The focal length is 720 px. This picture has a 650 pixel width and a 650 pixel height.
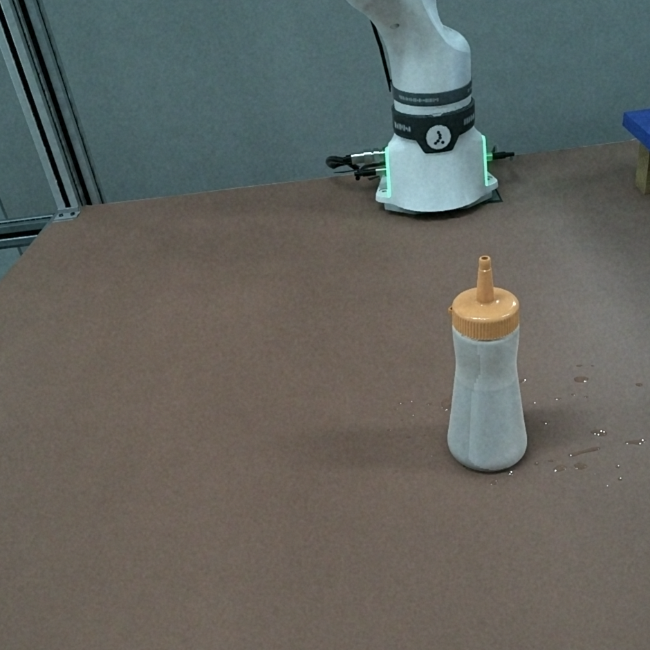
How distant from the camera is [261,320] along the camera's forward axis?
0.902 metres

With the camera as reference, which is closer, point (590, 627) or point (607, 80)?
point (590, 627)

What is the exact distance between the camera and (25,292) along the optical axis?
1.057 metres

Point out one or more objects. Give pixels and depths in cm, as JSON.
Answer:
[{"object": "sauce bottle", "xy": [477, 437], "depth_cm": 61.8}]

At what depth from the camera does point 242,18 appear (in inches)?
67.33

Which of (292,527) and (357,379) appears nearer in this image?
(292,527)

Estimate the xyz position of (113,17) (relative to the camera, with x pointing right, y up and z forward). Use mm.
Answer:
(-508, 736, 1711)

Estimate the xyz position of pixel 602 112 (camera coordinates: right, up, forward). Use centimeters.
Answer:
(70.4, 53.9, 182.6)

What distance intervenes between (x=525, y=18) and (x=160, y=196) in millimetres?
1033

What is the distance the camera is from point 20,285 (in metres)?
1.079

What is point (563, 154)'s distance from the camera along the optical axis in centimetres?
122.2

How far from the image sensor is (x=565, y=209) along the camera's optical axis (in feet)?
3.437

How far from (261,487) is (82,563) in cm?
16.6

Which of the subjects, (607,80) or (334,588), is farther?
(607,80)

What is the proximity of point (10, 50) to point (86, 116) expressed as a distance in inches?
27.88

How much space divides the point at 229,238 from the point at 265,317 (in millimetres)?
257

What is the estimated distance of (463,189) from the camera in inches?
41.57

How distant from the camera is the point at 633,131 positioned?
101.8 centimetres
